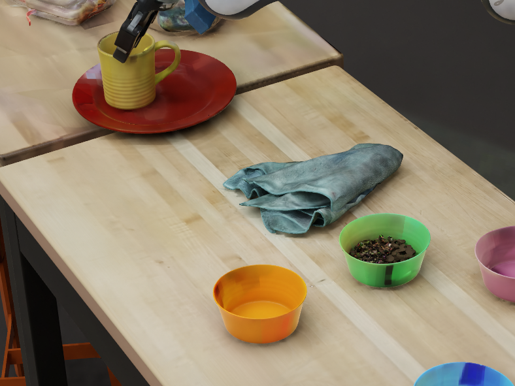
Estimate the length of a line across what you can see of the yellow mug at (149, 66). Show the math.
Real size: about 12.3 cm
Edge pixels: (102, 73), (179, 62)
Size in pixels = sqrt((179 - 102)^2 + (73 - 62)^2) = 78 px
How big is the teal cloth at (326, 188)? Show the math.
Real size: about 21.4 cm
Edge pixels: (242, 205), (388, 177)
Size in pixels = sqrt((388 - 242)^2 + (205 - 177)^2) = 149 px
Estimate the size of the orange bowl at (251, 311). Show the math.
Real size: about 11.5 cm
Edge pixels: (217, 304), (303, 304)
Size in pixels = 303 - 217 = 86 px
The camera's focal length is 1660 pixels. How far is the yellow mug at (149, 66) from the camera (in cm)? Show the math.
Distance from the camera = focal length * real size / size in pixels = 1660 * 12.3 / 78 = 261.8 cm
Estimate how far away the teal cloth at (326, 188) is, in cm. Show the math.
Distance from the camera = focal length * real size / size in pixels = 1660 * 21.4 / 149 = 238.4 cm
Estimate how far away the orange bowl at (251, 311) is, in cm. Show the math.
Distance from the camera = focal length * real size / size in pixels = 1660 * 11.5 / 86 = 222.0 cm
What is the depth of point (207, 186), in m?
2.414
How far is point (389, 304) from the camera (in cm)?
214.1
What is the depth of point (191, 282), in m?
2.216
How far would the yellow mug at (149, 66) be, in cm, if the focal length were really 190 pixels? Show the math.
Distance from the camera = focal length * real size / size in pixels = 190 * 12.3 / 78 = 30.0 cm
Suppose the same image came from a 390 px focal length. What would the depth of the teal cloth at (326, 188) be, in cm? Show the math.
Distance from the camera = focal length * real size / size in pixels = 390 * 21.4 / 149 = 56.0 cm
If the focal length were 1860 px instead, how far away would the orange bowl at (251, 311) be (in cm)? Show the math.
Distance from the camera = focal length * real size / size in pixels = 1860 * 11.5 / 86 = 248.7 cm
